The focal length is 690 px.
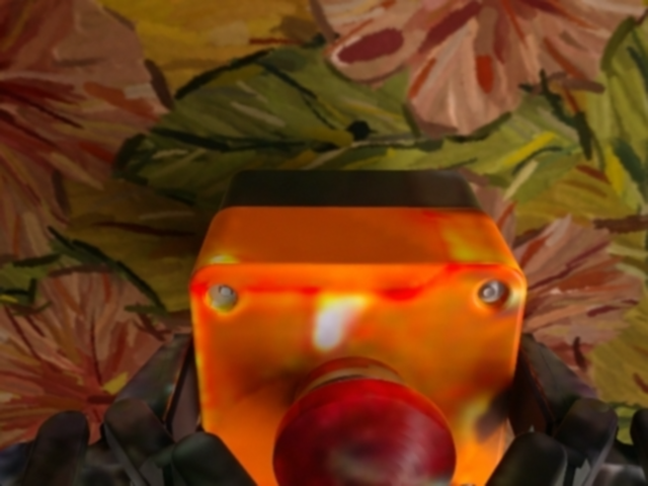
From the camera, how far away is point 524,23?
216 millimetres

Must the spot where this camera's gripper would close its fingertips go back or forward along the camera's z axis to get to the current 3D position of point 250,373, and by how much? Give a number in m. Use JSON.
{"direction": "back", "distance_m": 0.033}

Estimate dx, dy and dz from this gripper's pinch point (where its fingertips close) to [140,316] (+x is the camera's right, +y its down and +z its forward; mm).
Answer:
(-79, 4, 72)

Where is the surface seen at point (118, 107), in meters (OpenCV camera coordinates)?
(-0.069, -0.045, 0.229)

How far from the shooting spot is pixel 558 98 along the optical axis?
227 mm

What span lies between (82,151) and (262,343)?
11.8cm

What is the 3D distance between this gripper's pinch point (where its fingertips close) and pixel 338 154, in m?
0.069

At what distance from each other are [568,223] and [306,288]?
0.133 m

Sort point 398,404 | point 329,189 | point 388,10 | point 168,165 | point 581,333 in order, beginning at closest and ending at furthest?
point 398,404 → point 329,189 → point 388,10 → point 168,165 → point 581,333

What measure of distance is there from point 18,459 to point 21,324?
0.145 m

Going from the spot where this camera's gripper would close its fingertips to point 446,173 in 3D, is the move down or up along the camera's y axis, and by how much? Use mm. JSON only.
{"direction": "up", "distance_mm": 45}

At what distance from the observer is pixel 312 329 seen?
6.15 inches

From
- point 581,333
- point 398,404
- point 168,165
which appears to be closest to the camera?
point 398,404

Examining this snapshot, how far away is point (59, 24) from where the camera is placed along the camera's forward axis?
21.8cm

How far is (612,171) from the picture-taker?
9.37 inches

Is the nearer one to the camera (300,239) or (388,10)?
(300,239)

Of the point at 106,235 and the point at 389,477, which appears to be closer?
the point at 389,477

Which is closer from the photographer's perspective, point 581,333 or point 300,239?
point 300,239

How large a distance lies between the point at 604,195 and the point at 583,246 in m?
0.020

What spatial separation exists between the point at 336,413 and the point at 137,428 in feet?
0.129

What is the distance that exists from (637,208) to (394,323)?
0.134 meters

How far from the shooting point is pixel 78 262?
0.256 meters

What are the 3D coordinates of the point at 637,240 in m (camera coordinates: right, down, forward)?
(0.114, -0.001, 0.250)

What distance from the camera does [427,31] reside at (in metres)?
0.218

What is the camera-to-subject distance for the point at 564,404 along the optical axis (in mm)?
149

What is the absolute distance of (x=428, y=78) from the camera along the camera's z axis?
0.736ft

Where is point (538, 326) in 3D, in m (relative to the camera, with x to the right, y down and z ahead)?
(0.083, 0.032, 0.266)
